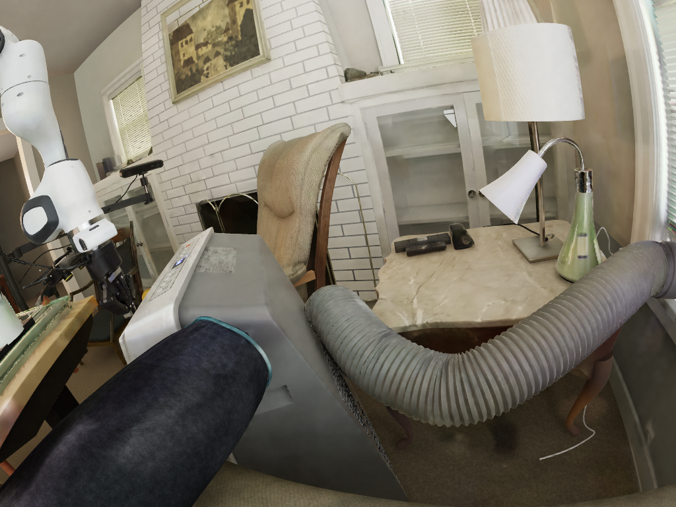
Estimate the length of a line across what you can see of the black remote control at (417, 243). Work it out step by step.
Real span ≈ 18.5 cm
Edges: (394, 247), (450, 238)
Span in the image = sqrt((450 - 394)^2 + (247 - 238)^2) = 57 px
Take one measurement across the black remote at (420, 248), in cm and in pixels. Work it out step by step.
Real span ≈ 13.0 cm
Edges: (406, 251), (446, 245)
Span in the image = sqrt((446 - 406)^2 + (251 - 245)^2) = 40 px
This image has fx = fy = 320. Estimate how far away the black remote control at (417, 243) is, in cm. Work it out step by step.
Distance from the camera = focal length * real span / span in the image = 320 * 18.5 / 57 = 103.9 cm
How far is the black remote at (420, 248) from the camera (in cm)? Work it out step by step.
Distance from the camera = focal length * real span / span in the image = 320 * 13.0 / 40 = 104.0 cm
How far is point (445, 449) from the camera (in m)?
0.893
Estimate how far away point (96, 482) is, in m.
0.143
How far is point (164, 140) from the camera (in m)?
1.939
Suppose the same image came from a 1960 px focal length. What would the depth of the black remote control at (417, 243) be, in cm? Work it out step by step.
Distance from the camera = focal length * real span / span in the image = 1960 * 18.5 / 57 = 636.1 cm
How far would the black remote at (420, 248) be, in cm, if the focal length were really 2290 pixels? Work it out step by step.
Distance from the camera = focal length * real span / span in the image = 2290 * 13.0 / 40 = 744.2 cm
